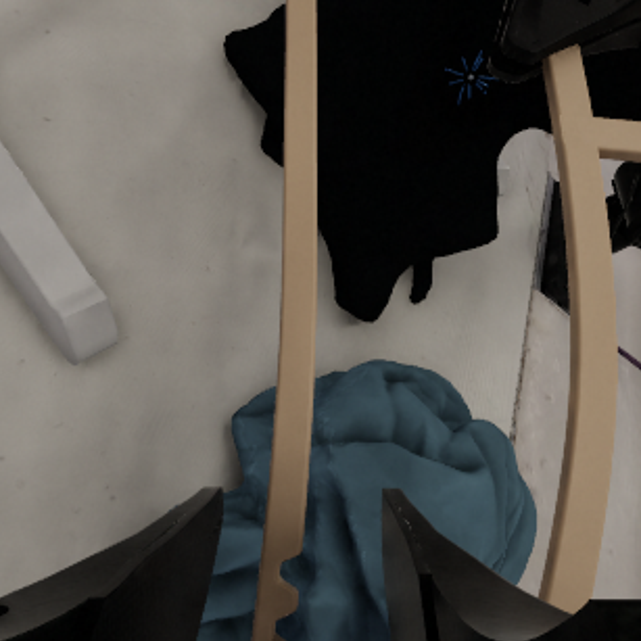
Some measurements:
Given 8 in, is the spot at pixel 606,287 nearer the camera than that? yes
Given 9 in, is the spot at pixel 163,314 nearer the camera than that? no
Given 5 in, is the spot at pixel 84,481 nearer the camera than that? no
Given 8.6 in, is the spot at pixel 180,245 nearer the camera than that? no
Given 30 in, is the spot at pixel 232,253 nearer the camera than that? yes
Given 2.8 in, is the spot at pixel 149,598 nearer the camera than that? no
